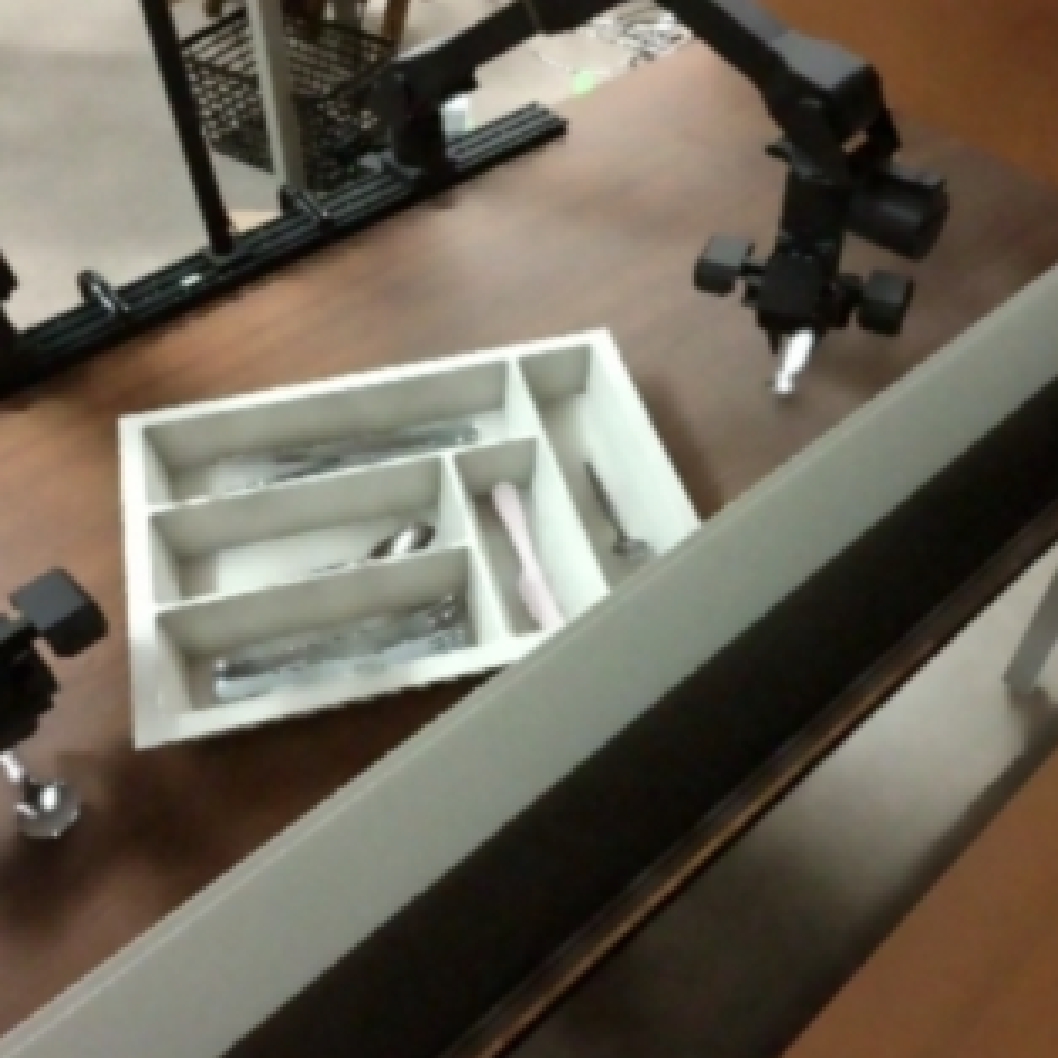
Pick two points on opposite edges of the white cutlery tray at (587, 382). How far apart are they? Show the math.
Real size: about 43.2 cm
Opposite edges: (128, 584), (680, 483)
Size in the image = sqrt((680 - 128)^2 + (584 - 483)^2) = 561 px
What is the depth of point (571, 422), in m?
1.051
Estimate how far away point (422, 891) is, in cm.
35.2
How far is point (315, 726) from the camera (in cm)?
83.7
